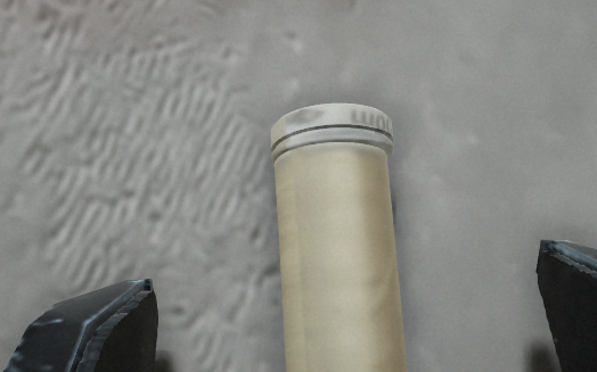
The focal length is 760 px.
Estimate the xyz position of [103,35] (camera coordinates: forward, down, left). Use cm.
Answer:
(12.7, -2.5, 3.3)

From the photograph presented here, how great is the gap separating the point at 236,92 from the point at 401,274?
4.0 cm

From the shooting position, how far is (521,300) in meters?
0.12

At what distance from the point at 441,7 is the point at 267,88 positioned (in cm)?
3.3

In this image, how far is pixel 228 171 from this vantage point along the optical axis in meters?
0.12

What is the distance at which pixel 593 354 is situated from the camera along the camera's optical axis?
0.279 feet

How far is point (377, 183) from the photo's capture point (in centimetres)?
10.5

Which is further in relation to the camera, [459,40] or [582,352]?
[459,40]

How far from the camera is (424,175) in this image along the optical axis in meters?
0.12

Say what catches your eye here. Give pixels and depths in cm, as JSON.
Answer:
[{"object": "pale yellow thread spool", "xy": [335, 150], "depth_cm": 10.4}]

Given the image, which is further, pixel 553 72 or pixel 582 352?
pixel 553 72

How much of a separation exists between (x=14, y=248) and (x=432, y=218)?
0.07 m

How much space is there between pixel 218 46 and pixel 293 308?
1.96 inches

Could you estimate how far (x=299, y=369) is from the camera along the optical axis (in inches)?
3.91

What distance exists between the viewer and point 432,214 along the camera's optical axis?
12.2 centimetres

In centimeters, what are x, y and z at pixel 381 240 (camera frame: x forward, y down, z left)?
(10.3, 0.7, -1.1)

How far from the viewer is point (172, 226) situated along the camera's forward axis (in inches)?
4.77
